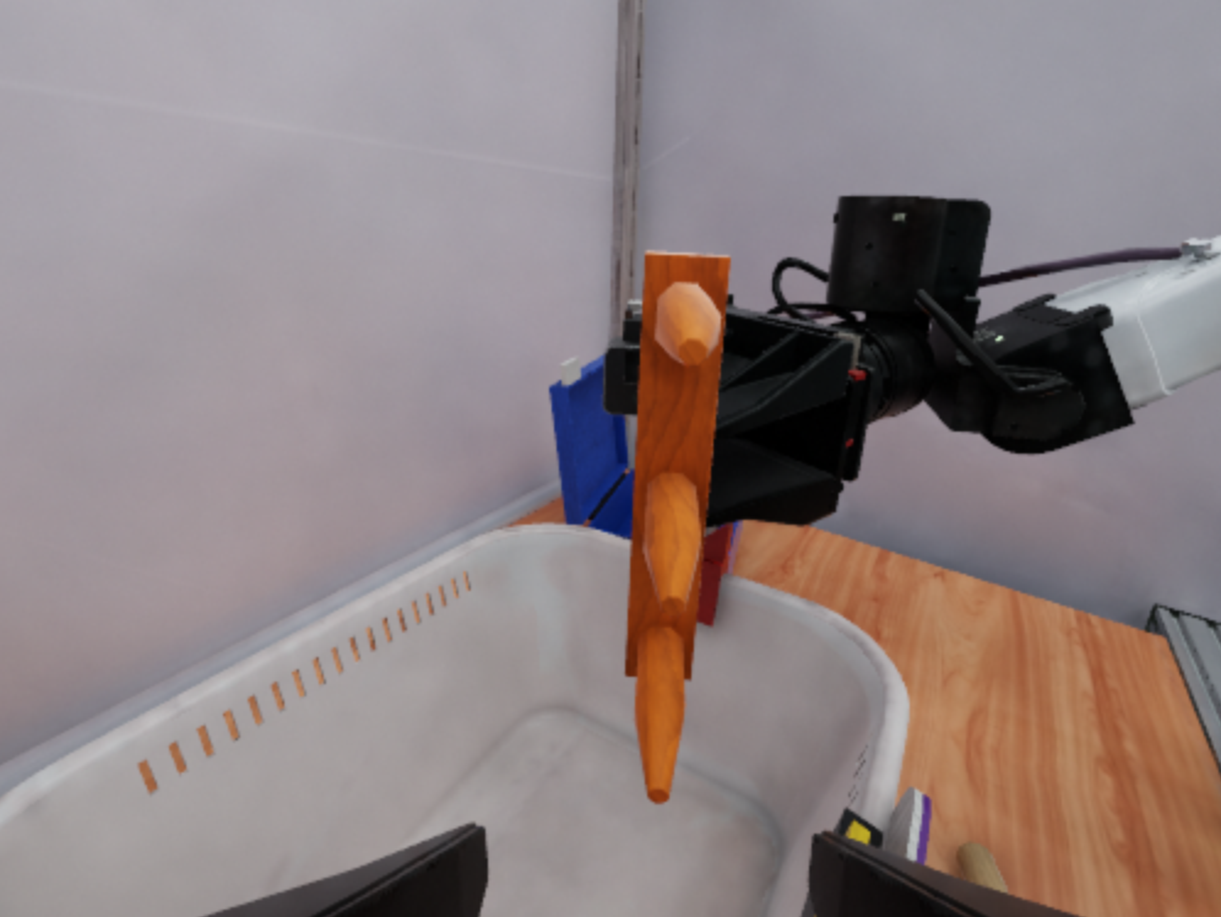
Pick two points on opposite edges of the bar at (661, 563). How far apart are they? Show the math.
Real span ≈ 13.3 cm
Opposite edges: (644, 778), (688, 252)
Apparent span = √((688 - 644)² + (778 - 252)²) = 528 px
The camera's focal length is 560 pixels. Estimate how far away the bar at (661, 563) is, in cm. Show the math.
Depth = focal length · real span / apparent span = 560 · 13.3 / 528 = 14.1 cm
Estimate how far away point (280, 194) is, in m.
0.467
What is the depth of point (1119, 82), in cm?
54.4
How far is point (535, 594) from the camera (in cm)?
43.0
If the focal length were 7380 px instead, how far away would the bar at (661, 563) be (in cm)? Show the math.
Depth = focal length · real span / apparent span = 7380 · 13.3 / 528 = 185.9 cm
